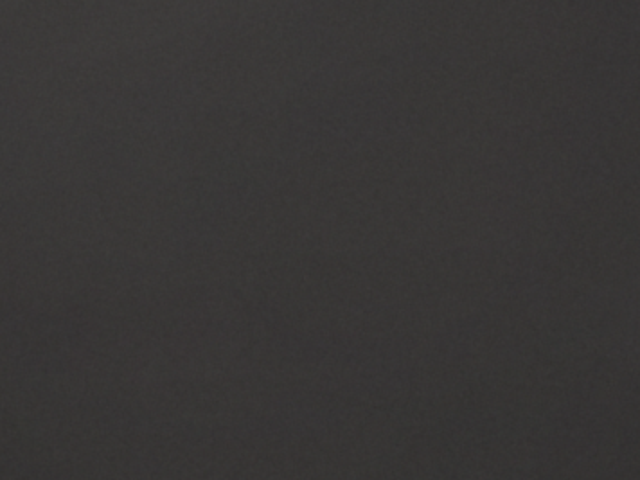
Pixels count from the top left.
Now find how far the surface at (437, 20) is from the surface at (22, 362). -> 3 cm
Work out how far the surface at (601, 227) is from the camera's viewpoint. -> 6 cm
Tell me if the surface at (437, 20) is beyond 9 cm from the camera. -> no
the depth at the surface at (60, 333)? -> 7 cm
